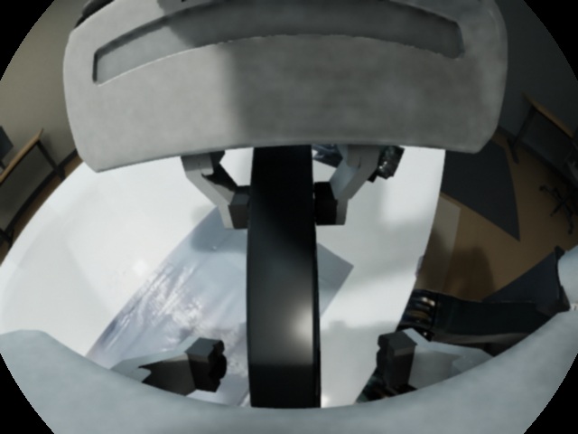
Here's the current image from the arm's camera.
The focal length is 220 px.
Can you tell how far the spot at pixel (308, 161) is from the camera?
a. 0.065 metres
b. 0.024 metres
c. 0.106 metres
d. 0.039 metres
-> c
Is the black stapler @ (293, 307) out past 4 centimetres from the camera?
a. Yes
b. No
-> a
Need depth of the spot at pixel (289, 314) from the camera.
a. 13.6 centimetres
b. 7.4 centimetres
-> b
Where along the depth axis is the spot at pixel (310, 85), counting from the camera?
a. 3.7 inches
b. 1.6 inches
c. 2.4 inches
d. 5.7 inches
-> c
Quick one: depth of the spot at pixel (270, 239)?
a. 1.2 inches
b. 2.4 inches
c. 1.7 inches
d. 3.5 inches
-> d
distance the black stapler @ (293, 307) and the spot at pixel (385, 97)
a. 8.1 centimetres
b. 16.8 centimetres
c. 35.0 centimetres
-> a
